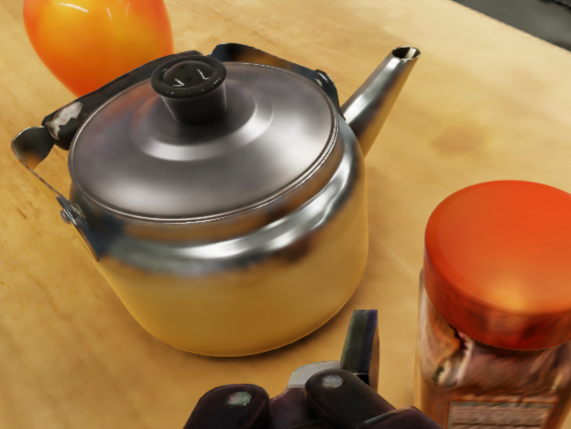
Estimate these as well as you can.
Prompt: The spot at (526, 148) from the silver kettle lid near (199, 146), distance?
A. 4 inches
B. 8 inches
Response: B.

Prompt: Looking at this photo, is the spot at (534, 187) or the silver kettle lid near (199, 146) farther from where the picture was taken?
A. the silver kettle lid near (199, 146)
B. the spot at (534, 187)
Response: A.

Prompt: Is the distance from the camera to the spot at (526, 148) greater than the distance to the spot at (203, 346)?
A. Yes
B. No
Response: A.

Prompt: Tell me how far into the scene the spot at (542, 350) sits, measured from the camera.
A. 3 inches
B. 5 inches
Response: B.

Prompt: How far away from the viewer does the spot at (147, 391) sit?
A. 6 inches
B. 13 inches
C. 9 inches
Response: C.

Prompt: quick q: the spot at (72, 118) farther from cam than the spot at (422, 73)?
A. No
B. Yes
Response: A.

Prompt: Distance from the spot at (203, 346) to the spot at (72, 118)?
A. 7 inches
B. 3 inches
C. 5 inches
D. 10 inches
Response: C.

